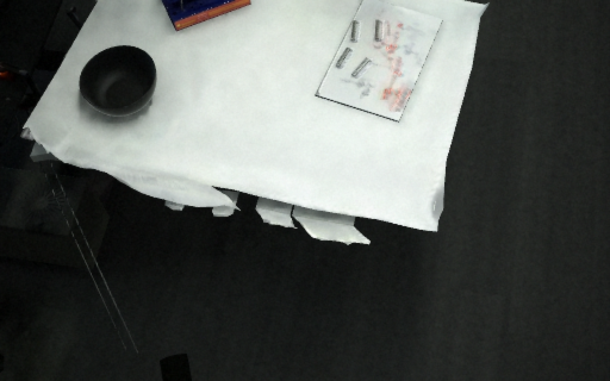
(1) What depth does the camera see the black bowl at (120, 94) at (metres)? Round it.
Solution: ~1.8 meters
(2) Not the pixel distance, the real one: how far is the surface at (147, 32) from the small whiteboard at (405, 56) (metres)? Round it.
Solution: ~0.6 meters
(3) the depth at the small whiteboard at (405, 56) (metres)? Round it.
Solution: ~1.8 meters
